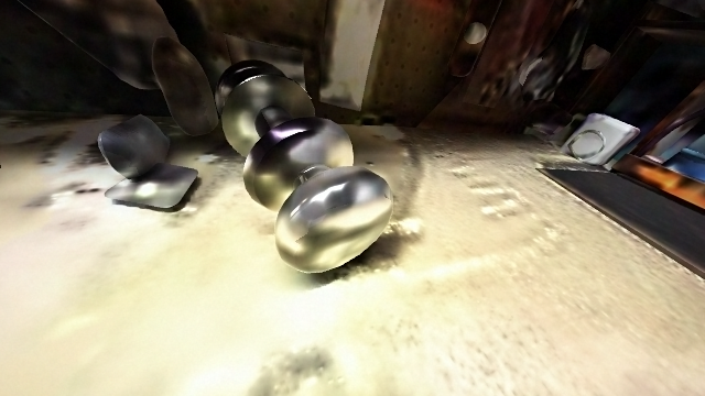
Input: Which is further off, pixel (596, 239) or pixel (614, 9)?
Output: pixel (614, 9)
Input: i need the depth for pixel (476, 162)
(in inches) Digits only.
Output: 11.9
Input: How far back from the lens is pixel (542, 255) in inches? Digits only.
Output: 7.1
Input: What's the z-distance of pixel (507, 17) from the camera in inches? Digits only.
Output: 11.1
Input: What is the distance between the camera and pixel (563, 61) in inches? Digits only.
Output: 14.1
